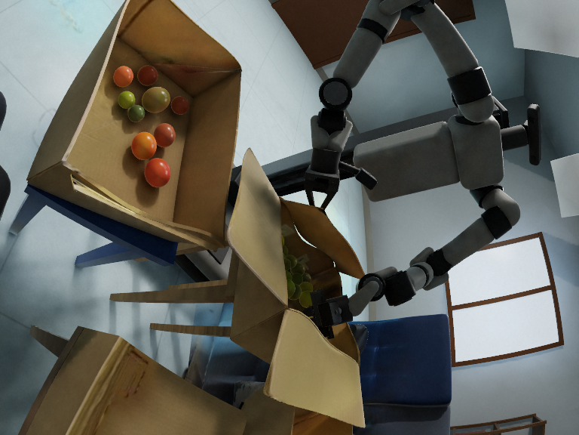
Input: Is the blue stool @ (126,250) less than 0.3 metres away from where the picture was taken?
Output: nope
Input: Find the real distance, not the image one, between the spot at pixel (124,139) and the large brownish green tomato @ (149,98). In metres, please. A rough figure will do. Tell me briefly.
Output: About 0.09 metres apart.
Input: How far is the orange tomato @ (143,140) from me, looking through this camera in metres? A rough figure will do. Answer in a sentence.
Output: It's roughly 0.46 metres from the lens.
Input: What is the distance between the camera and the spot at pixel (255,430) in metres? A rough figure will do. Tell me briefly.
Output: Close to 0.52 metres.
